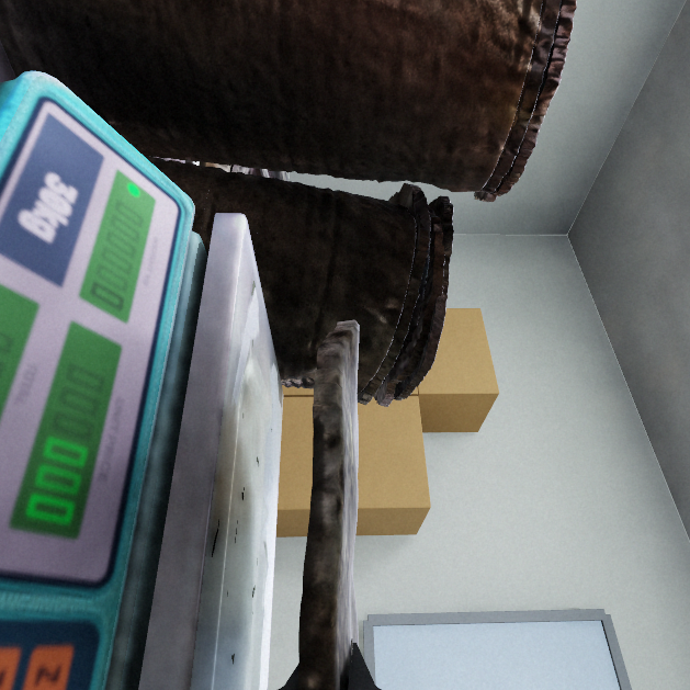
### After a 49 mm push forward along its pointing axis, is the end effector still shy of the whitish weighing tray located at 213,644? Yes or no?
No

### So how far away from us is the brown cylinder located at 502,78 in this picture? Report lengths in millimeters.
Approximately 325 mm.

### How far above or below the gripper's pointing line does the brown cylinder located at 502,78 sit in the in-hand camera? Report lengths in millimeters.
266 mm up.

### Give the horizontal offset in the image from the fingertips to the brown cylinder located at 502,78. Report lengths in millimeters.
Best guess: 106 mm right.

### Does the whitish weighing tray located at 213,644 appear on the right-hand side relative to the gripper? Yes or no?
No

